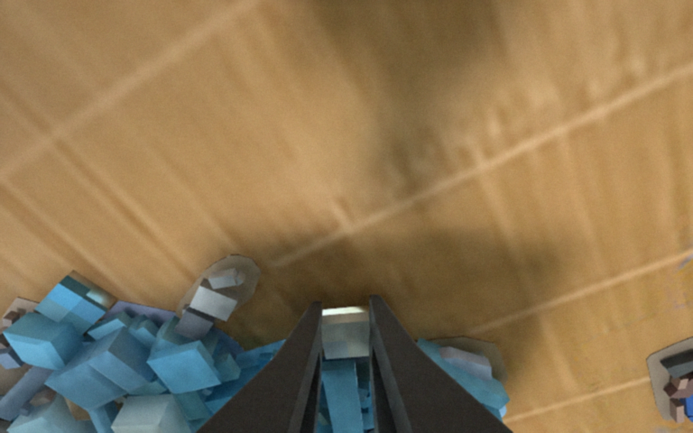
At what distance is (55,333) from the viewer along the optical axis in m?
0.107

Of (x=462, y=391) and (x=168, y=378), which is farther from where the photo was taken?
(x=168, y=378)

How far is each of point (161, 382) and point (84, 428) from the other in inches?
1.73

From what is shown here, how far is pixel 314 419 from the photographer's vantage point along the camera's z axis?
9.2 cm

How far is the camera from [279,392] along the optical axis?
64 mm

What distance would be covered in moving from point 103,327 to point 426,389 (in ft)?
0.338

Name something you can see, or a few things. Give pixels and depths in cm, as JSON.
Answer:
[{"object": "white square block", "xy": [344, 327], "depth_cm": 10.7}, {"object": "blue block", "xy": [78, 307], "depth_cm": 10.7}]

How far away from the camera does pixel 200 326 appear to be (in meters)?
0.110

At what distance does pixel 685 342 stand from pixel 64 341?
8.01 inches

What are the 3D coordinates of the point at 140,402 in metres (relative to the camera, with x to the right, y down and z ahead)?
(-0.065, 0.059, 0.113)

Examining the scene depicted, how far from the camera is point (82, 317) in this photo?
109 mm

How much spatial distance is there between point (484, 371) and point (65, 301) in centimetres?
13.3

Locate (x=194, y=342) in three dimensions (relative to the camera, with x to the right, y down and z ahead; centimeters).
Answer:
(-4.6, 3.8, 10.9)

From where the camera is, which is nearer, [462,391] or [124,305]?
[462,391]

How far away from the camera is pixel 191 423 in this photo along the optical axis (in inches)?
4.69

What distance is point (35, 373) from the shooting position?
4.65 inches

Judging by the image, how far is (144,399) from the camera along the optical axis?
114mm
